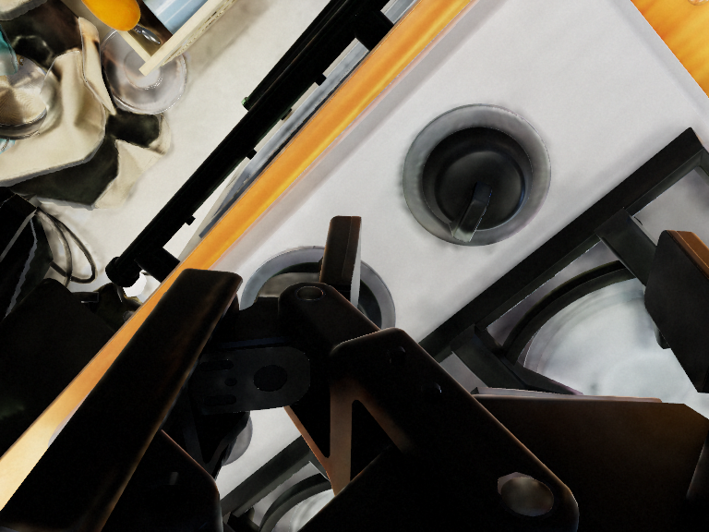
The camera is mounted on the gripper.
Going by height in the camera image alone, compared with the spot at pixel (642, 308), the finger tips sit higher.
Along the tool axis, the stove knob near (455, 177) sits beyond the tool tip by 0.042 meters.
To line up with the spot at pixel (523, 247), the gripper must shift right.
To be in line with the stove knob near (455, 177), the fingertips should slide 0.009 meters to the left.
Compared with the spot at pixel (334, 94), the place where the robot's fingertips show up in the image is lower.
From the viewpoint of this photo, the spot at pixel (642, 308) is 0.234 meters away.
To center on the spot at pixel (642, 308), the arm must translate right.
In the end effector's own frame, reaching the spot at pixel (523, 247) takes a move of 0.019 meters to the right, 0.029 meters down and 0.057 meters forward.
